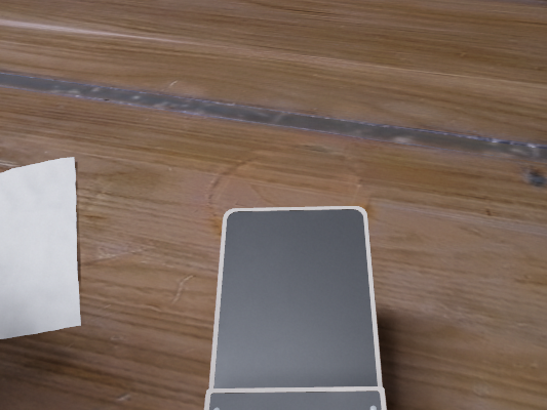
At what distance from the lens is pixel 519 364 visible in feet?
0.979

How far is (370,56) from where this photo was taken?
0.539m

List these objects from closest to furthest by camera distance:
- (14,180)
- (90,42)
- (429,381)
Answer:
(429,381), (14,180), (90,42)

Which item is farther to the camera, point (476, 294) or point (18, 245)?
point (18, 245)

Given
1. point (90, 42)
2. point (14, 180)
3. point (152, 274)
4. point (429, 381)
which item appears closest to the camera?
point (429, 381)

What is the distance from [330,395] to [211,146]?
26.2cm

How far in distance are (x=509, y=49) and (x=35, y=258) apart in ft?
1.342

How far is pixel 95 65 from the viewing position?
21.69 inches

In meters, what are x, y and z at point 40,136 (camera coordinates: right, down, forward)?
(-0.168, -0.049, 0.469)

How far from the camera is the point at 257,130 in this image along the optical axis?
1.514ft

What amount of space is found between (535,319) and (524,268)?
36mm

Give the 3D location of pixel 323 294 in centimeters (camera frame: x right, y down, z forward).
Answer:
(2.0, 3.5, 24.8)

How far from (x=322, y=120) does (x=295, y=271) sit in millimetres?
231

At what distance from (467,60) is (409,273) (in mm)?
253

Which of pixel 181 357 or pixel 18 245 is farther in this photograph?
pixel 18 245

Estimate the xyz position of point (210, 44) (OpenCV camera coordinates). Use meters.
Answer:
(-0.055, -0.142, 0.571)

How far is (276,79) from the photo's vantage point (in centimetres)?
51.7

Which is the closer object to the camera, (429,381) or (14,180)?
(429,381)

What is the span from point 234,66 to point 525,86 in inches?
9.22

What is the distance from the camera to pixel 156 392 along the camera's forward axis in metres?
0.298

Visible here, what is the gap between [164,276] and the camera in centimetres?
35.5

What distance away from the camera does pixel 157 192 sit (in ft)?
1.354

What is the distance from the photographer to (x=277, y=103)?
489 mm
